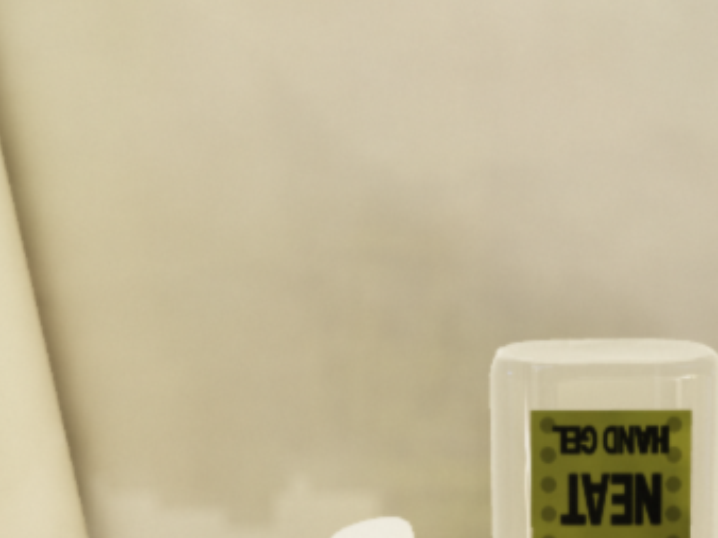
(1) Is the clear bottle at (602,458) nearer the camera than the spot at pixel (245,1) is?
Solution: Yep
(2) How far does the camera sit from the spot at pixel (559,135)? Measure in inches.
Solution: 7.6 in
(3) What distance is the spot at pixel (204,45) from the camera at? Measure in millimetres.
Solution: 204 mm
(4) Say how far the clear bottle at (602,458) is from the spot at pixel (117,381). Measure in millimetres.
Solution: 102 mm
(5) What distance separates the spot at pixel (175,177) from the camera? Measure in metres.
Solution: 0.207 m
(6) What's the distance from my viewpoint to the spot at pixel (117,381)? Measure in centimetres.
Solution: 21.3 cm
